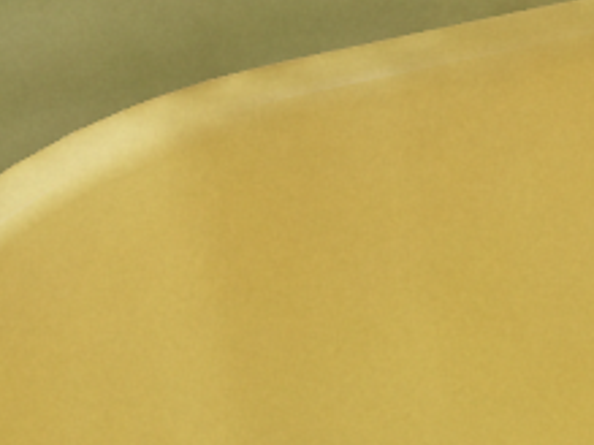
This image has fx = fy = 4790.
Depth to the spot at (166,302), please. approx. 415 millimeters
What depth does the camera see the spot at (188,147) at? approx. 406 millimeters
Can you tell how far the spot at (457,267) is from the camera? approx. 421 millimeters
